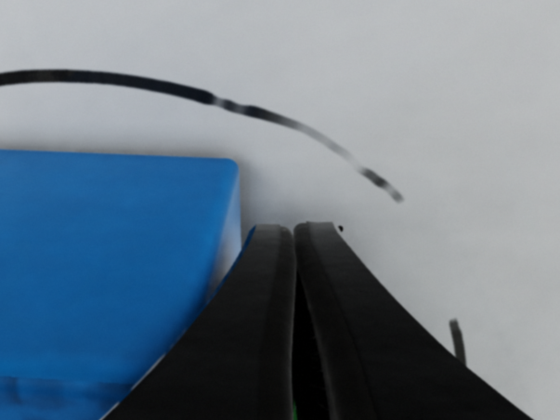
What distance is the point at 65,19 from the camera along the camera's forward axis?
0.076m

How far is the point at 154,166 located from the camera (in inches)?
3.16

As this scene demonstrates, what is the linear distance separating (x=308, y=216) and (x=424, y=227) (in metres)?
0.021

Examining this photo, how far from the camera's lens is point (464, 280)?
9.8 centimetres

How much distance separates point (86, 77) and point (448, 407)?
7.2 cm

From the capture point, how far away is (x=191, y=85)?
80 millimetres

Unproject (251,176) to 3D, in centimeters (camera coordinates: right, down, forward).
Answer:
(-0.5, -0.6, 8.8)

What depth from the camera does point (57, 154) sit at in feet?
0.273

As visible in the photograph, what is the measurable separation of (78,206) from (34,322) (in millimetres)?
23

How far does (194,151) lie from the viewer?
8.6cm

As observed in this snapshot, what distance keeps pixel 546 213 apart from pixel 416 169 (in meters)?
0.025

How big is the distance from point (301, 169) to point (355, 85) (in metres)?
0.017

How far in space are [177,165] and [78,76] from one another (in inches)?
0.85

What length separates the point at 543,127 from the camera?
81 millimetres

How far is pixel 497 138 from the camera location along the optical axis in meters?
0.082

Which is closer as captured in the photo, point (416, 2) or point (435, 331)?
point (416, 2)

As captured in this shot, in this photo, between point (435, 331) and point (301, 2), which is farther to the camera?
point (435, 331)

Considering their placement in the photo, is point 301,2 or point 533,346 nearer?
point 301,2

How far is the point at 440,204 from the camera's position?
0.293 ft

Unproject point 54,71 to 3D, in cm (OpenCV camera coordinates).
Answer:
(-3.6, -2.2, 8.0)

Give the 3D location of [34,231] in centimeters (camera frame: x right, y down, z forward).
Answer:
(-3.1, 0.3, 6.4)
